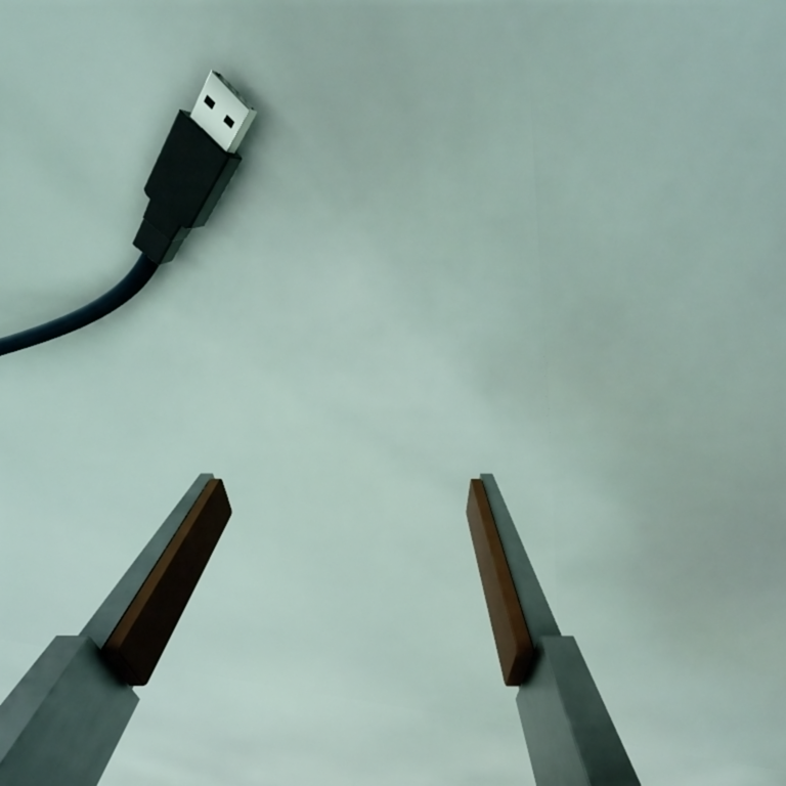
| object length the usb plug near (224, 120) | 56 mm. |
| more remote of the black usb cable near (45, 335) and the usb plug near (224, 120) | The black usb cable. |
